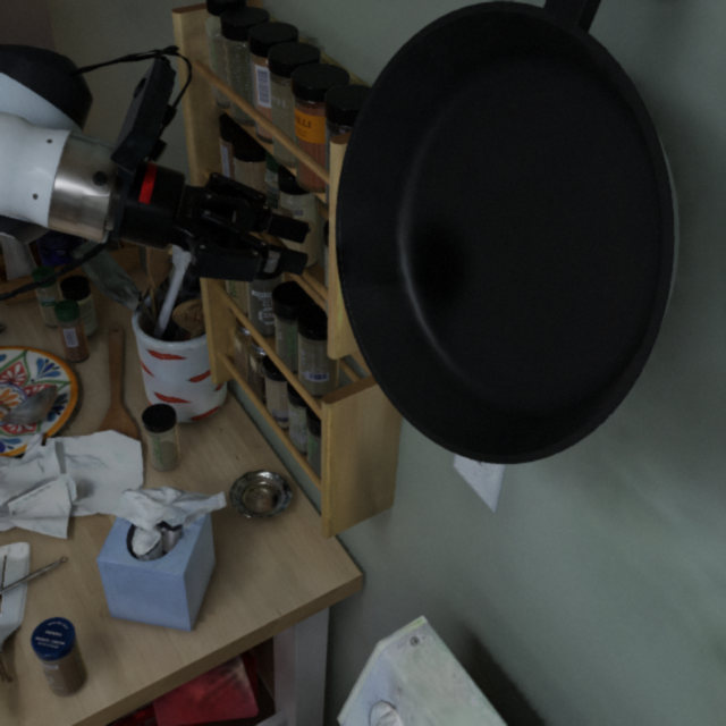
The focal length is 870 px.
The frying pan near [531, 303] lies at roughly 546 mm from the camera.
Of the wooden utensil near [119, 412] and the wooden spice shelf near [372, 439], the one nearer the lens is the wooden spice shelf.
By my estimate, the white pasta server near [177, 255] is 1361 mm from the camera.
